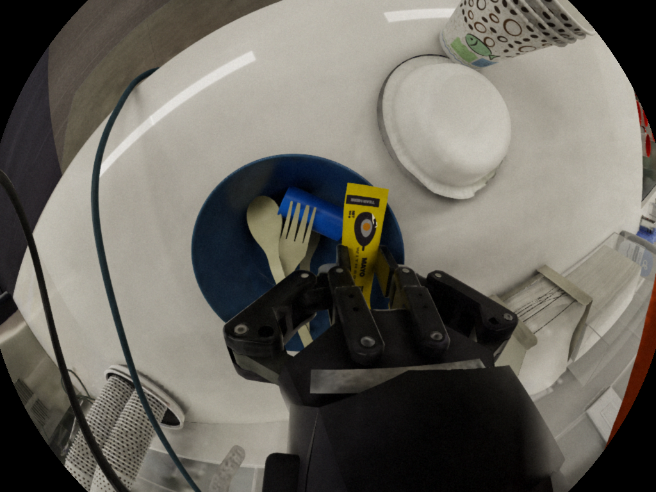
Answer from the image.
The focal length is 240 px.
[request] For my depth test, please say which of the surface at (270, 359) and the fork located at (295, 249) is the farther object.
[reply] fork located at (295, 249)
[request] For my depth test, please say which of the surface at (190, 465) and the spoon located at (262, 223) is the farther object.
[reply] surface at (190, 465)
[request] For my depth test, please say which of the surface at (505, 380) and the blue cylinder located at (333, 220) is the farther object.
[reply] blue cylinder located at (333, 220)
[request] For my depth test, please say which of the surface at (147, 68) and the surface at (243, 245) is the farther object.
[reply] surface at (147, 68)
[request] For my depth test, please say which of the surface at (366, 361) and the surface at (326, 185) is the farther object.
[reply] surface at (326, 185)
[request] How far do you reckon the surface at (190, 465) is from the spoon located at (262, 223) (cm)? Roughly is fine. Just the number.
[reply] 58
